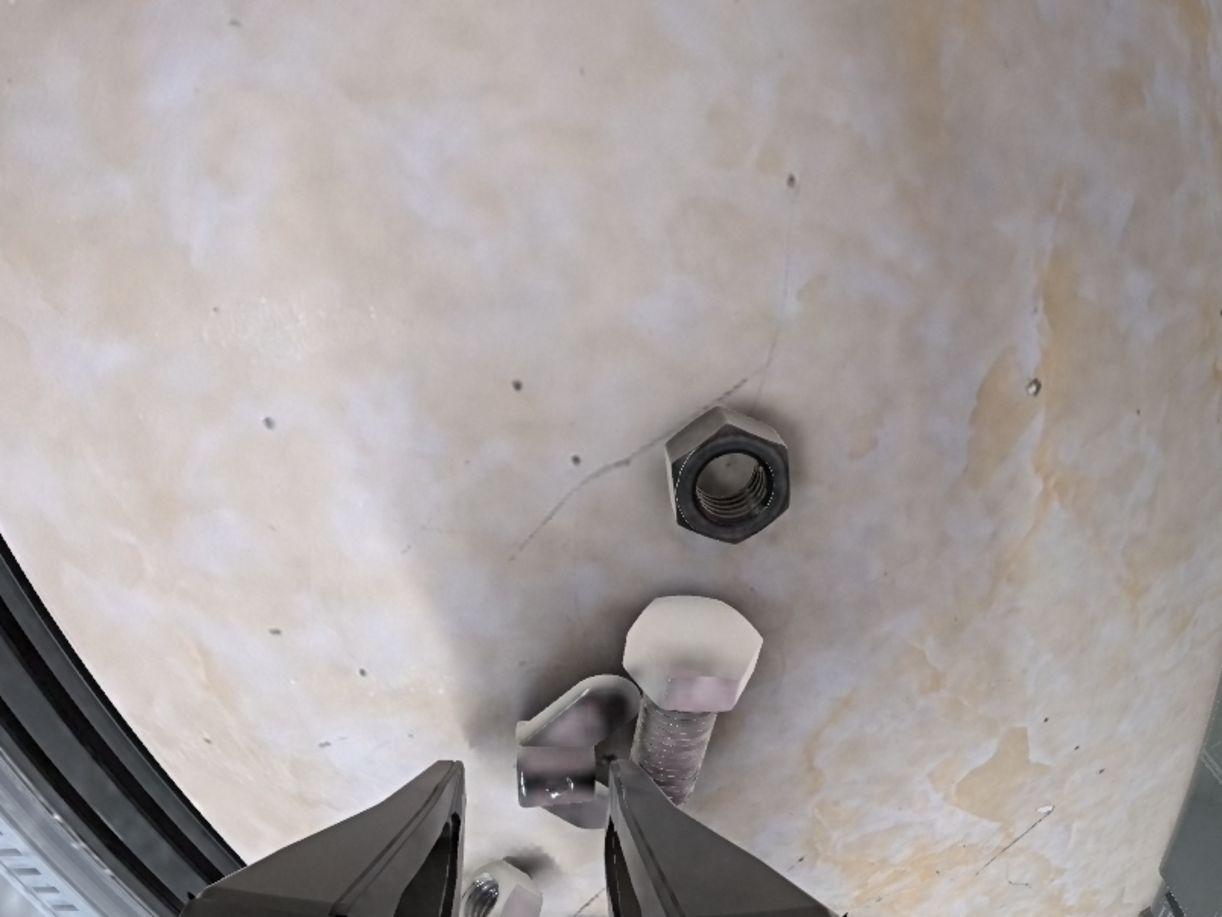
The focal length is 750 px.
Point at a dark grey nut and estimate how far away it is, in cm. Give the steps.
Location: (759, 499)
Edges: (721, 406), (735, 544)
Span in pixels = √((735 − 721)² + (544 − 406)²) = 139 px
Physical span ≈ 2.5 cm
Distance = focal length × physical span / span in pixels = 750 × 2.5 / 139 = 13.5 cm
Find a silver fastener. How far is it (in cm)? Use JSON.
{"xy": [569, 793], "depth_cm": 14.7}
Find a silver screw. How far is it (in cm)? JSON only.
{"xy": [704, 644], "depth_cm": 13.5}
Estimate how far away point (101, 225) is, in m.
0.118
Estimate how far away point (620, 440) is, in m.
0.136
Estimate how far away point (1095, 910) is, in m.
0.216
